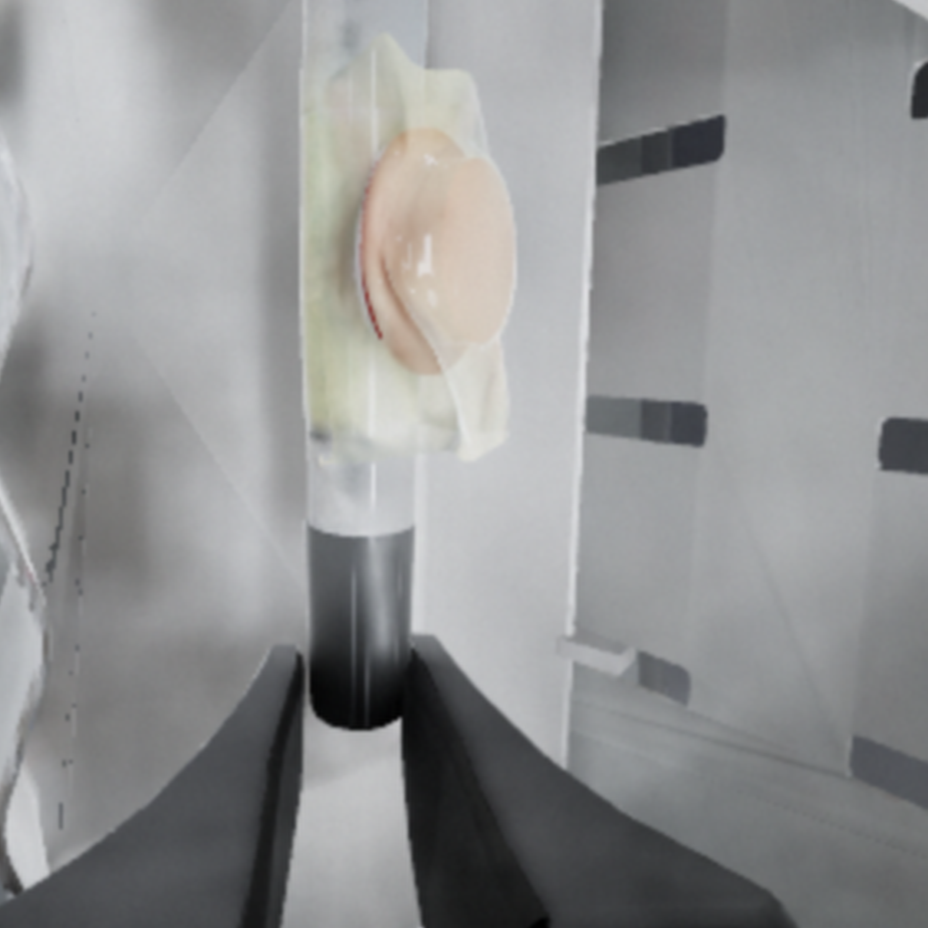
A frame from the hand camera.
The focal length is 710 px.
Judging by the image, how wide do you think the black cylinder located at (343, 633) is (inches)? 0.6 inches
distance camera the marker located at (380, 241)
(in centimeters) 7.4 centimeters
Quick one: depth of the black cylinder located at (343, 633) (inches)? 3.9 inches
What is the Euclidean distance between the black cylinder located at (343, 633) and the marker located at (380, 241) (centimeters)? 5.4 centimeters
